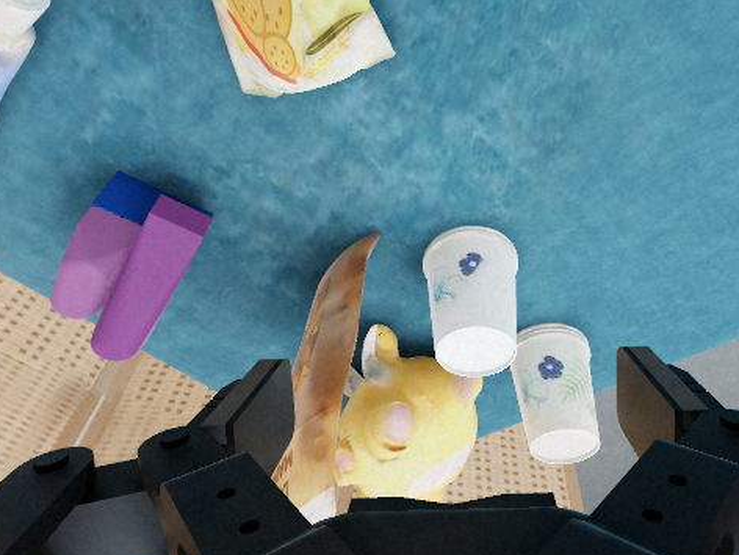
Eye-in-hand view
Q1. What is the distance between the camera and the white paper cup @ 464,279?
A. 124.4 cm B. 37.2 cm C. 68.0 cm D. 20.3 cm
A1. B

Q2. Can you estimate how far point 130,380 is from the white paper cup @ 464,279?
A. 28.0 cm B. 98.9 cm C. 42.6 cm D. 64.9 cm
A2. B

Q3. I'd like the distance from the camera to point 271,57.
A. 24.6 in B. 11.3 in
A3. B

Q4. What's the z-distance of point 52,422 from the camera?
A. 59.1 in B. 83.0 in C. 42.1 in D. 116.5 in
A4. C

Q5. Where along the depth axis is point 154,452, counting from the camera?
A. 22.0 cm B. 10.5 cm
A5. B

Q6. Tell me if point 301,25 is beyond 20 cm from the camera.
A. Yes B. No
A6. A

